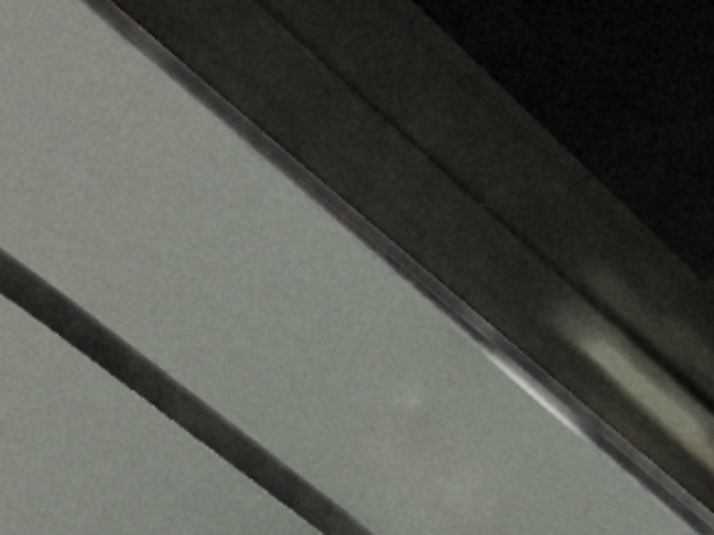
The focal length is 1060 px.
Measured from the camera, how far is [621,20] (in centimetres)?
33.5

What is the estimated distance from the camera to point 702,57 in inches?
13.56

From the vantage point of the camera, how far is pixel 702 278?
34.3 centimetres

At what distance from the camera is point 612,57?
13.14 inches

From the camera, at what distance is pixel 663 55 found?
13.38 inches

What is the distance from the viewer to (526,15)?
325 millimetres
